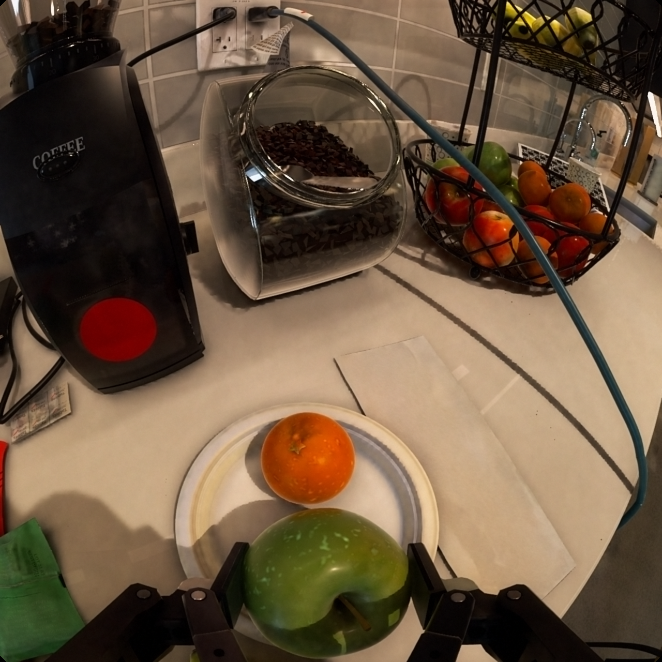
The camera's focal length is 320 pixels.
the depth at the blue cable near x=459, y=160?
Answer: 21.2 centimetres
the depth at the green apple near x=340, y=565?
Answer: 8.6 centimetres
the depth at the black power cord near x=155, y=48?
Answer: 18.9 centimetres
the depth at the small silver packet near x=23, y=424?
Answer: 17.2 centimetres
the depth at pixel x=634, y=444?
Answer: 16.0 centimetres
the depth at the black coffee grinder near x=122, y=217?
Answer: 13.0 centimetres
